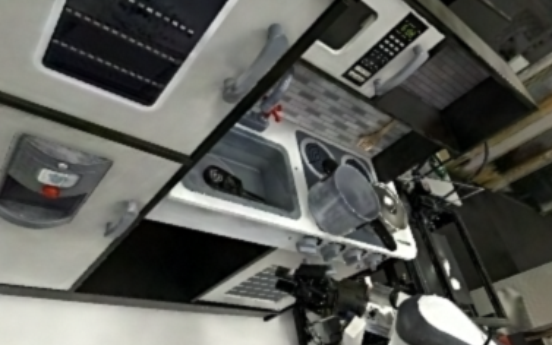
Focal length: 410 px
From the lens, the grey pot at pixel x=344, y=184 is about 858 mm away.
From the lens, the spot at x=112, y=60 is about 409 mm away.
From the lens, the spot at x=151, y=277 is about 996 mm away.
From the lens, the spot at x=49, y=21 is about 365 mm away.
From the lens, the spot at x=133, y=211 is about 595 mm away.
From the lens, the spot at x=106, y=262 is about 941 mm away.
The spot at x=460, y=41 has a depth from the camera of 659 mm.
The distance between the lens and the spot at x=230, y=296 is 1060 mm.
